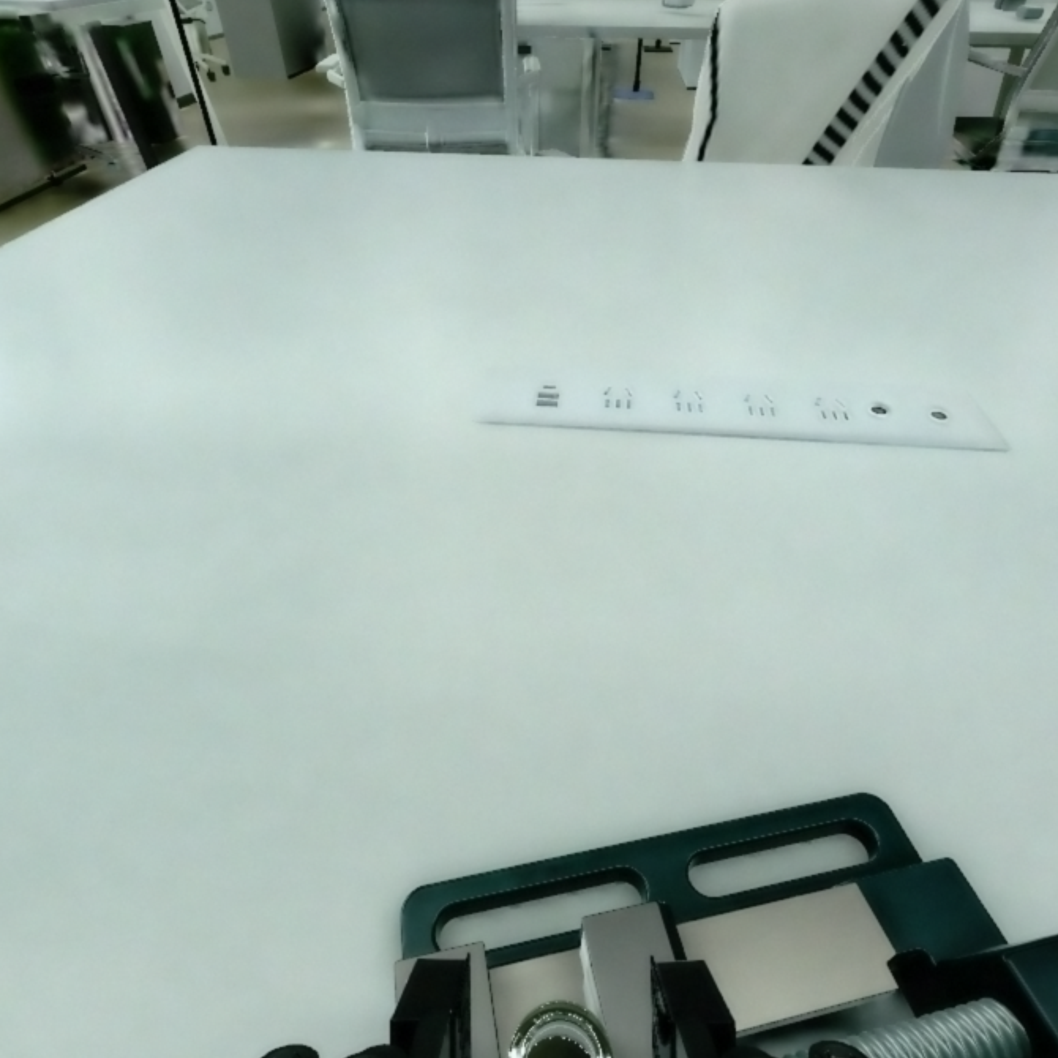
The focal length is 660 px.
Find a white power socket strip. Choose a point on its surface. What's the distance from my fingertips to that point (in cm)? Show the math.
Where the fingertips would meet: pixel (560, 997), depth: about 10.9 cm
White power socket strip: pixel (564, 389), depth: about 40.4 cm
Ahead = object depth - fingertip depth = 40.4 - 10.9 = 29.5 cm
Right of the fingertips: about 0.8 cm
Down from the fingertips: about -18.9 cm
Total distance = sqrt(ahead^2 + right^2 + down^2) = sqrt(29.5^2 + 0.8^2 + (-18.9)^2) = 35.0 cm
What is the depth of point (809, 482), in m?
0.342
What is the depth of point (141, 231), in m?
0.610
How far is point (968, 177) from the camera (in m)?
0.779
